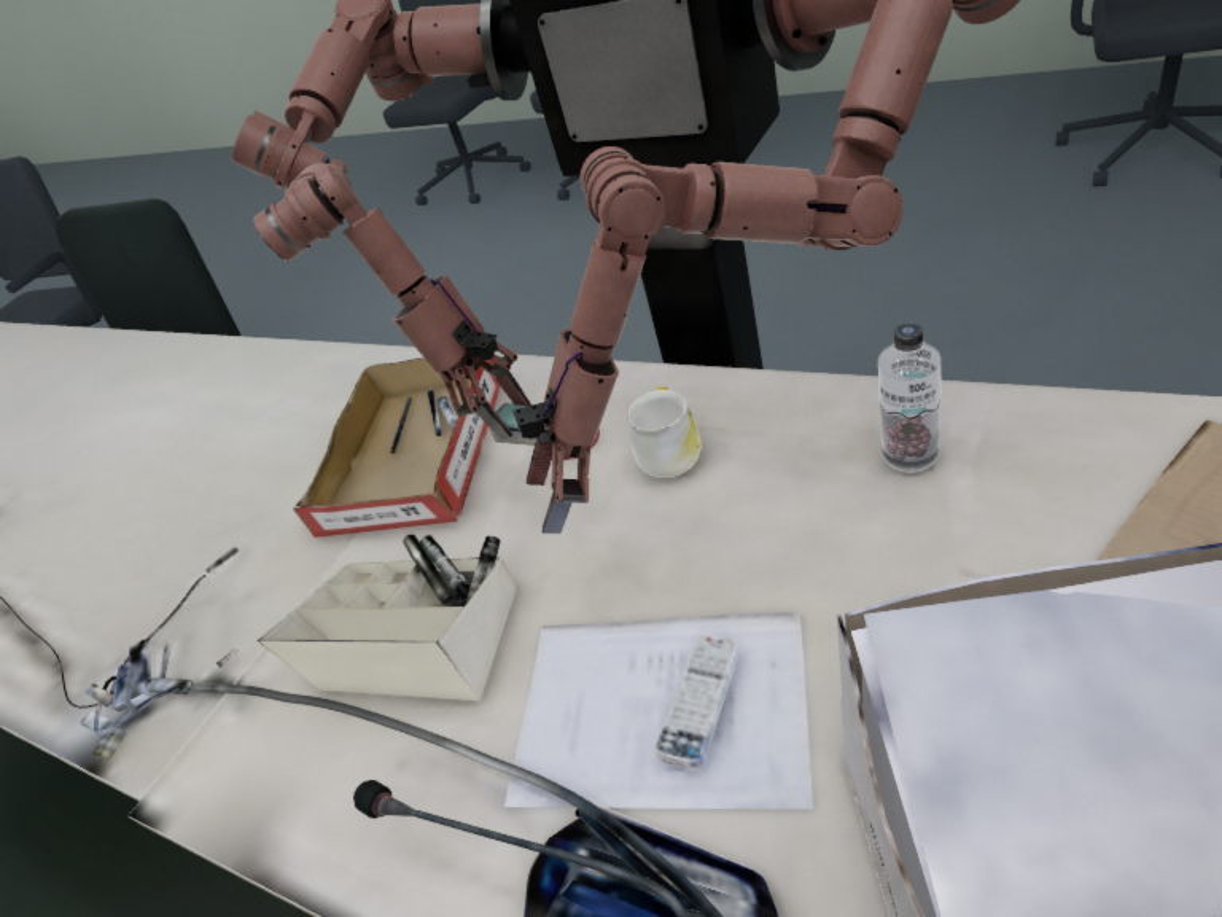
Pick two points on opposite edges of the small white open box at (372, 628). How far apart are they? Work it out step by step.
Real size: about 26.1 cm
Edge pixels: (272, 628), (504, 628)
Size in the image = 504 - 272 = 232 px
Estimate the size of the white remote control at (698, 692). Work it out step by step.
Real size: about 14.3 cm
Edge pixels: (676, 765), (717, 635)
Size in the image = sqrt((717 - 676)^2 + (765 - 635)^2) = 136 px
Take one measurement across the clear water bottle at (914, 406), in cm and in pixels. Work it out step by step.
Real size: about 6.5 cm
Edge pixels: (880, 406), (940, 406)
Size in the image = 940 - 880 = 60 px
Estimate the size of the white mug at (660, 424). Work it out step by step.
Real size: about 12.0 cm
Edge pixels: (649, 391), (677, 475)
Size in the image = sqrt((677 - 649)^2 + (475 - 391)^2) = 89 px
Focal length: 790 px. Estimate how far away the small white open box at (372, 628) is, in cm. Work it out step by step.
Depth = focal length * real size / size in the image = 790 * 26.1 / 232 = 88.9 cm
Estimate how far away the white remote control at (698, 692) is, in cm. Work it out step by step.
Depth = focal length * real size / size in the image = 790 * 14.3 / 136 = 83.1 cm
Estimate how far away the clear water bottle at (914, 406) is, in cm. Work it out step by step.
Depth = focal length * real size / size in the image = 790 * 6.5 / 60 = 85.6 cm
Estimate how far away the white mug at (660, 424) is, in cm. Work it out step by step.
Depth = focal length * real size / size in the image = 790 * 12.0 / 89 = 106.5 cm
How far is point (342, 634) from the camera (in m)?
0.951
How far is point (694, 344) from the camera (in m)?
1.361
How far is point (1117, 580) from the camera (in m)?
0.542
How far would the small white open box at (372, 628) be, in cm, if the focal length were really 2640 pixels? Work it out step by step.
Depth = focal length * real size / size in the image = 2640 * 26.1 / 232 = 297.0 cm
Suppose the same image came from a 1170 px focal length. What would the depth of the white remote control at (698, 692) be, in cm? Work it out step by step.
Depth = focal length * real size / size in the image = 1170 * 14.3 / 136 = 123.0 cm
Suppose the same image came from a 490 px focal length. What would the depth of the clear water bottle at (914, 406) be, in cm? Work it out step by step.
Depth = focal length * real size / size in the image = 490 * 6.5 / 60 = 53.1 cm
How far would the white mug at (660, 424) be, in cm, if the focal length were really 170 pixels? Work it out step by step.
Depth = focal length * real size / size in the image = 170 * 12.0 / 89 = 22.9 cm
